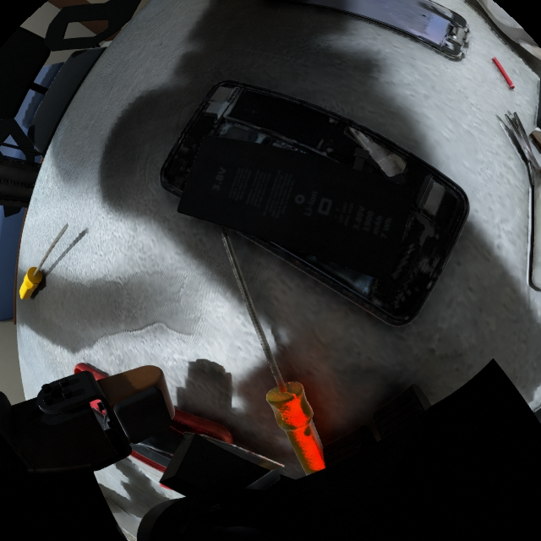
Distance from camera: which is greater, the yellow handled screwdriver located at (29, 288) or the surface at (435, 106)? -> yellow handled screwdriver located at (29, 288)
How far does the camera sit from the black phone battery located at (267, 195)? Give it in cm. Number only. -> 9.0
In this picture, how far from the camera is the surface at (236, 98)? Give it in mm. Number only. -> 95
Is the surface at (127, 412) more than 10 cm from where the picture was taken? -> No
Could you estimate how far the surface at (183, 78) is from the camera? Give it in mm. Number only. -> 108
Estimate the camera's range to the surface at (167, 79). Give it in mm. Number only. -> 111
